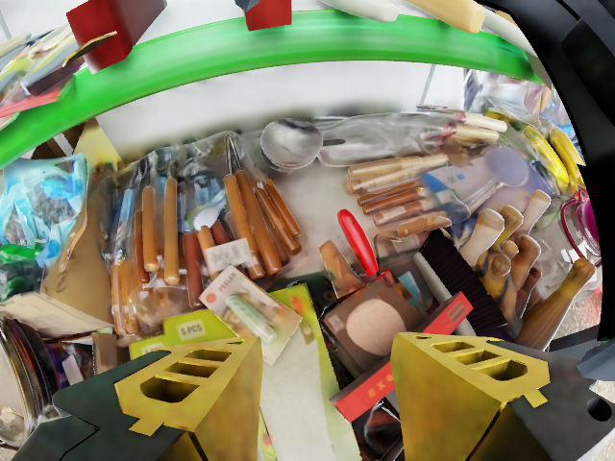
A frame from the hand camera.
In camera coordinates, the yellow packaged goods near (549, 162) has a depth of 437 millimetres.
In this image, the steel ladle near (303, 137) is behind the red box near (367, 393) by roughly 176 millimetres.
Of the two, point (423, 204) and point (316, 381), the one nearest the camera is point (316, 381).
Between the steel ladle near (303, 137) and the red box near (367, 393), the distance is 374 millimetres.
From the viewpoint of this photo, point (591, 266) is 240 millimetres away.
